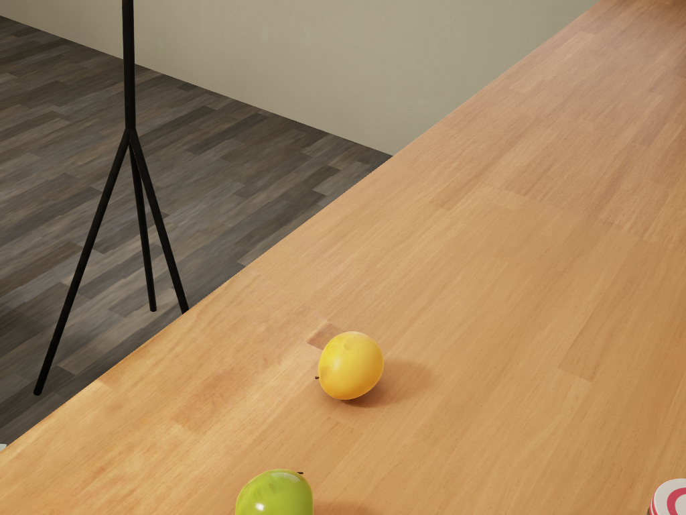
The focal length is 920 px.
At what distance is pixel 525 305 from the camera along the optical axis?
1.303 m

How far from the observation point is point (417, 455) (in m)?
1.035

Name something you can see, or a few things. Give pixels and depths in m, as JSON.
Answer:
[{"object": "yellow fruit", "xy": [355, 351], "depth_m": 1.063}]

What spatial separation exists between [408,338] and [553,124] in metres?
0.803

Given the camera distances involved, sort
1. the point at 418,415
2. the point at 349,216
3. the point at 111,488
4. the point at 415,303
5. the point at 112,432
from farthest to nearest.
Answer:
the point at 349,216, the point at 415,303, the point at 418,415, the point at 112,432, the point at 111,488

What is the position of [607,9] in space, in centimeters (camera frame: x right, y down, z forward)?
(72.6, -67.8, 252.5)

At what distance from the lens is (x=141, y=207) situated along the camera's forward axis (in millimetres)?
2297

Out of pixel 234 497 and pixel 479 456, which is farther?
pixel 479 456

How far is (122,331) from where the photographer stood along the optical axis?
258.8cm

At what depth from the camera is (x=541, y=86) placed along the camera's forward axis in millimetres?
2001

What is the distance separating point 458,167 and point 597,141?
33.7cm

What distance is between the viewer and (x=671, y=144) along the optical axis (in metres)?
1.819

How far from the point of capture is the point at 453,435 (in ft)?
3.505

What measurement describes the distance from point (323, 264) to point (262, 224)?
5.993ft

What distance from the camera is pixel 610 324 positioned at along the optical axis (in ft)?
4.223

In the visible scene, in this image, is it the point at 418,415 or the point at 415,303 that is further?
the point at 415,303

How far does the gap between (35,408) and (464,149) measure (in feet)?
4.250

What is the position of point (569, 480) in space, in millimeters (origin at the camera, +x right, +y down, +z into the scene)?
(252, 248, 1028)
